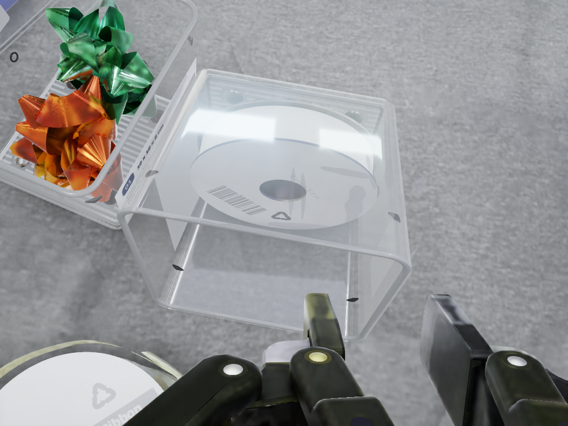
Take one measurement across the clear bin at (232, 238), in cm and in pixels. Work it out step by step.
Real size ~ 9.2 cm
Opposite edges: (137, 178), (407, 227)
Size in pixels = sqrt((407 - 137)**2 + (227 - 178)**2) = 274 px
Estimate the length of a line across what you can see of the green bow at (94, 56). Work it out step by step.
Real size ~ 5.5 cm
Opposite edges: (70, 7), (123, 115)
Size in pixels = sqrt((123 - 70)**2 + (115 - 7)**2) = 120 px
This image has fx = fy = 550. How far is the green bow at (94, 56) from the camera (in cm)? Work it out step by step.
Depth = focal length * real size / size in pixels = 550 * 5.5 / 120 = 25.2 cm
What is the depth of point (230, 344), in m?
0.263
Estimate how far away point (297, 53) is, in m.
0.323
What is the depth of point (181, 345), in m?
0.262
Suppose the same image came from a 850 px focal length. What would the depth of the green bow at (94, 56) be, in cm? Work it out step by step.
Depth = focal length * real size / size in pixels = 850 * 5.5 / 120 = 39.0 cm
